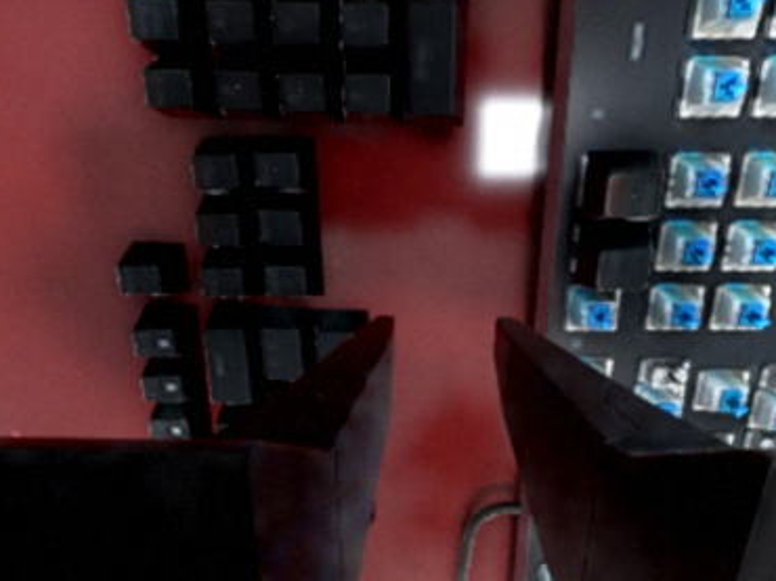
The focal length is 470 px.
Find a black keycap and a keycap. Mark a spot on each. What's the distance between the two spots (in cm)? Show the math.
Black keycap: pixel (158, 261), depth: about 15.2 cm
Keycap: pixel (185, 84), depth: about 13.3 cm
Gap across the image: about 5.5 cm
Depth gap = 15.2 - 13.3 = 1.9 cm
Total distance = sqrt(gap across the image^2 + depth gap^2) = sqrt(5.5^2 + 1.9^2) = 5.8 cm
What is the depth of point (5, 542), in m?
0.037
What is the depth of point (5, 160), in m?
0.154
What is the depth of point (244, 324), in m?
0.158
